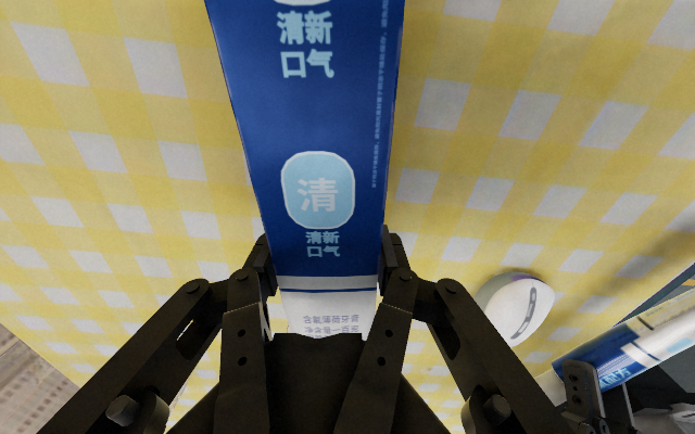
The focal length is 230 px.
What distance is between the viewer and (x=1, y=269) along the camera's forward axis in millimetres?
215

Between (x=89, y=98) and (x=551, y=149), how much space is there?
0.962 feet

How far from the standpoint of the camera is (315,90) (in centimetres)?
6.9

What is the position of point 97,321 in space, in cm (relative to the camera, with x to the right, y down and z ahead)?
(-28.9, 12.1, 26.1)

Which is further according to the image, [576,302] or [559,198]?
[576,302]

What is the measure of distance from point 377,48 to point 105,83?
0.17m

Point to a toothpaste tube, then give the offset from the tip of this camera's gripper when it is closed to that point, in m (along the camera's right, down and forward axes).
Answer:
(667,333), offset (0.253, 0.075, 0.031)

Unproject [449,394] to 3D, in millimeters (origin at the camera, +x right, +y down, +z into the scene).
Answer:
(162, 283, 360)

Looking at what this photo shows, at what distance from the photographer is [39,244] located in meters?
0.20

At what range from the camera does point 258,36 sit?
2.45 inches

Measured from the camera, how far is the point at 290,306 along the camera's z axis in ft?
0.42

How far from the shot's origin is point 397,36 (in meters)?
0.06

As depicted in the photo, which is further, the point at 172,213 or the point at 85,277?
the point at 85,277

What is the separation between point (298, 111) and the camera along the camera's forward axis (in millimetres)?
72

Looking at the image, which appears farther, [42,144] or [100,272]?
[100,272]

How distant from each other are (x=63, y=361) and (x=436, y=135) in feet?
1.77

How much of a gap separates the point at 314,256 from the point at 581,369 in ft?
0.86

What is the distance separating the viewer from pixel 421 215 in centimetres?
18.0
